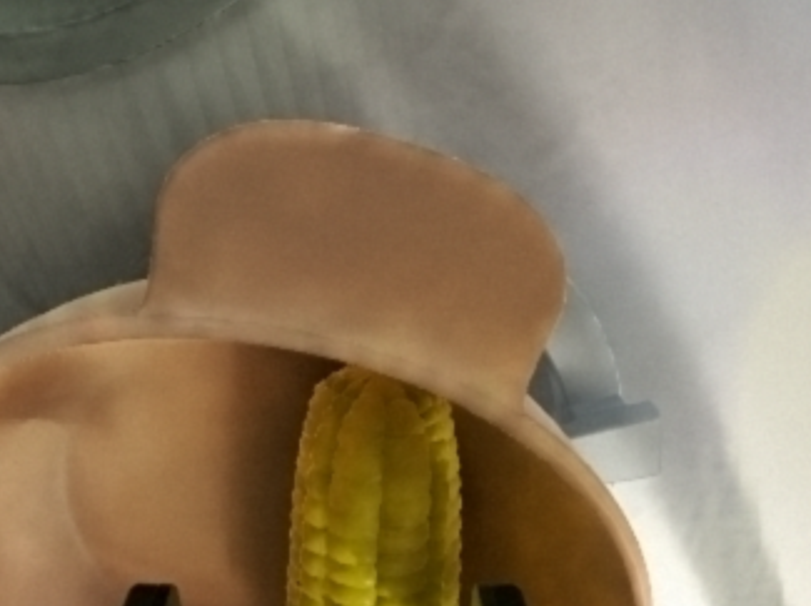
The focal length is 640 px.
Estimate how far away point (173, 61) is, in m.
0.123
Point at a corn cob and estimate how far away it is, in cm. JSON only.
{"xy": [353, 547], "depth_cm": 8.9}
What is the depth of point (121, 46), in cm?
12.0
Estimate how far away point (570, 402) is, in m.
0.136
